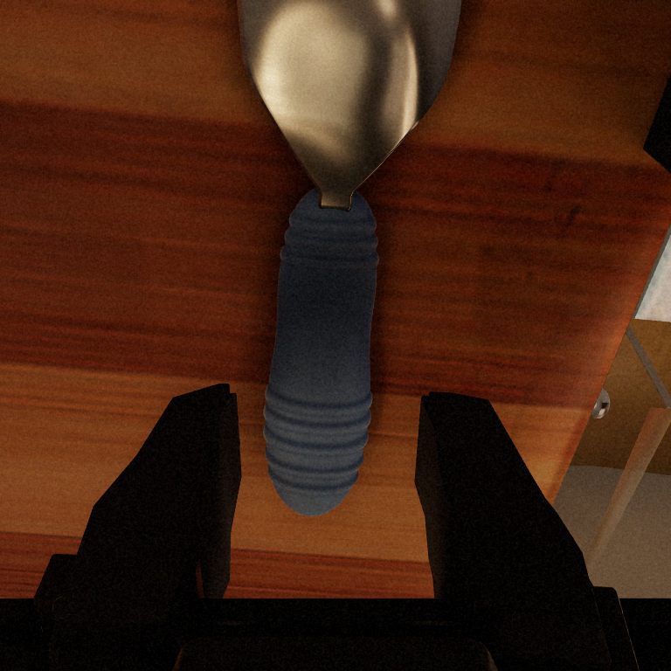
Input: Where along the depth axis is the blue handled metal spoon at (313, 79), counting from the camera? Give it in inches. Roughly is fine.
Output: 4
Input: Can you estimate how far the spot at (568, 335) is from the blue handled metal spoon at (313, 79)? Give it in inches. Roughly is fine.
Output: 3
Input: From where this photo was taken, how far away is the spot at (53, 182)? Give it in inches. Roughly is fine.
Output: 5
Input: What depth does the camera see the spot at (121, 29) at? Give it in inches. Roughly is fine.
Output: 5
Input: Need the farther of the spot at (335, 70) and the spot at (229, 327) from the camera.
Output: spot at (229, 327)
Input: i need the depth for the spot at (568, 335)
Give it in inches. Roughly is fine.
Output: 6
